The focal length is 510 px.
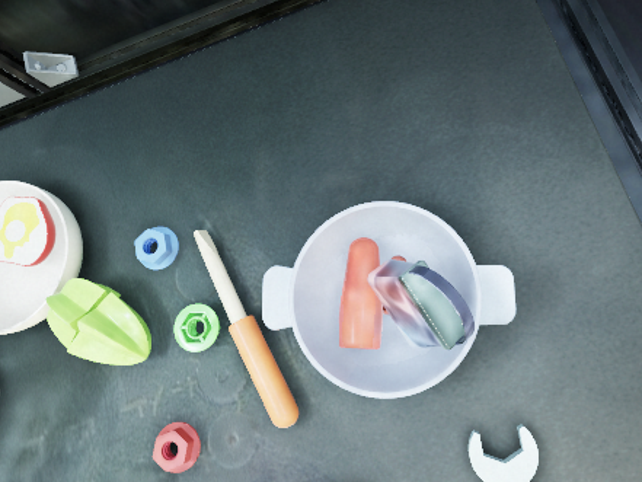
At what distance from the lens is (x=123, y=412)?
0.400m

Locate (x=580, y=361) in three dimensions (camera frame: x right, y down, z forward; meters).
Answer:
(0.174, 0.081, 0.337)

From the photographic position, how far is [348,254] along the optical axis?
35.5 centimetres

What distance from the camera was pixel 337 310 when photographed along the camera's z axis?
36.9 centimetres

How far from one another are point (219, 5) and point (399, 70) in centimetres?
15.8

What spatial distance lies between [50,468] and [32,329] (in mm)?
103

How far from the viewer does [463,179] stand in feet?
1.221

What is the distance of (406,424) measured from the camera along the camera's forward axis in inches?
13.98

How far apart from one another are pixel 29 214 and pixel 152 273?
0.344 feet

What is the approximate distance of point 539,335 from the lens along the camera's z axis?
0.345m

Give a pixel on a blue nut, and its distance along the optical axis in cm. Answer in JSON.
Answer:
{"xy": [169, 252], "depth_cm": 40.5}

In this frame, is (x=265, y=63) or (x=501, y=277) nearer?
(x=501, y=277)

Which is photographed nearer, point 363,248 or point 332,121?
point 363,248

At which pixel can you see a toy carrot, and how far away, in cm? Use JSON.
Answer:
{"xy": [360, 329], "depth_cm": 33.5}

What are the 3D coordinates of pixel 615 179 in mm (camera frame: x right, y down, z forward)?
(210, -44, 349)

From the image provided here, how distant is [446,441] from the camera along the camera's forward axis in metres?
0.348

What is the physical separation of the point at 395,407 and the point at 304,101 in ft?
0.789

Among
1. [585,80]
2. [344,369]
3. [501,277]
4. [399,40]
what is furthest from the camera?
[399,40]

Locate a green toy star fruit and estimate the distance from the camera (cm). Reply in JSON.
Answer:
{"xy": [130, 342], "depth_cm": 37.9}

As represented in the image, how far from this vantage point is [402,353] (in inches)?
14.00
